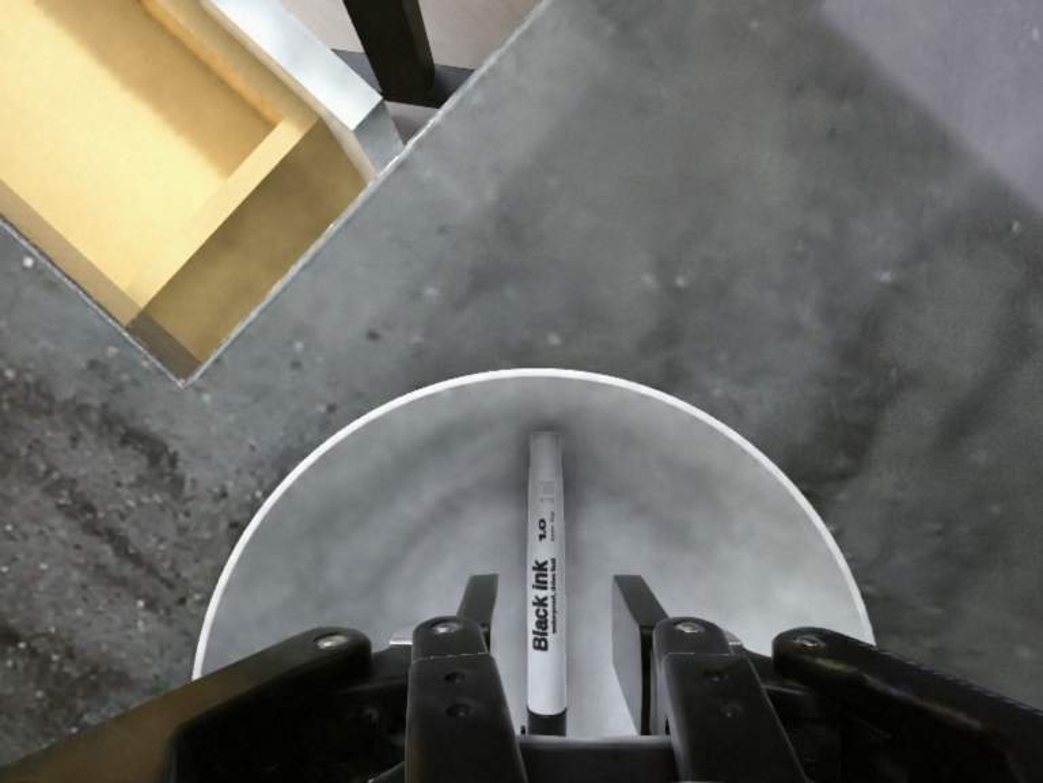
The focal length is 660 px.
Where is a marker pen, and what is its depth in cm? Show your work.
Pixel: (552, 677)
Opposite edges: (544, 432), (547, 714)
Span in pixels = √((547 − 544)² + (714 − 432)²) = 282 px
True span ≈ 8.5 cm
Depth = focal length × true span / span in pixels = 660 × 8.5 / 282 = 19.9 cm
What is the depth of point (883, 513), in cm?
23.2
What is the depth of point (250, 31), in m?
0.279
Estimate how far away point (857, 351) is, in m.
0.233
